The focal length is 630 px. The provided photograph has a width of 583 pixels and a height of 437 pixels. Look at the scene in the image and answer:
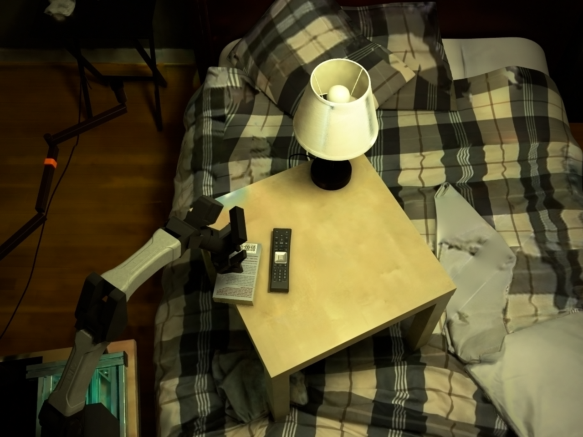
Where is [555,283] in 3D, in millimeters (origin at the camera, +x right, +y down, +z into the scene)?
(889, 218, 2115)

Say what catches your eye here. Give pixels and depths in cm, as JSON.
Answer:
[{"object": "table lamp", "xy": [322, 118], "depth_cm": 151.7}, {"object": "black remote control", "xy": [282, 281], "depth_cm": 165.6}, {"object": "folding tray table", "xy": [58, 27], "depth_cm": 275.5}]

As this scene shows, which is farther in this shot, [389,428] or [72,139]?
[72,139]

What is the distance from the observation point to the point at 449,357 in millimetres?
1993

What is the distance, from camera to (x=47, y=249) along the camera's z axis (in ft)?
9.662

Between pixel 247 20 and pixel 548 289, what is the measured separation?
5.293ft

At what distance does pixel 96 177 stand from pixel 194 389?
1.564m

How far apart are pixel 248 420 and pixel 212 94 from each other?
1.288m

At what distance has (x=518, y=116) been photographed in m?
2.432

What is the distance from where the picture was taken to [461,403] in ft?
6.322

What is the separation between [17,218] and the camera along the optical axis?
9.941 feet

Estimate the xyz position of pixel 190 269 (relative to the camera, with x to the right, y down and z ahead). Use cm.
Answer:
(-35.2, 17.7, 218.4)

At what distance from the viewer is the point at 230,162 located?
7.763 ft

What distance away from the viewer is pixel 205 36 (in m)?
2.757

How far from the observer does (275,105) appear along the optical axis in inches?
99.69

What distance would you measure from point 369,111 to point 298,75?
36.69 inches

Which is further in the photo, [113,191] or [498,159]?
[113,191]

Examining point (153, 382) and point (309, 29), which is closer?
point (309, 29)
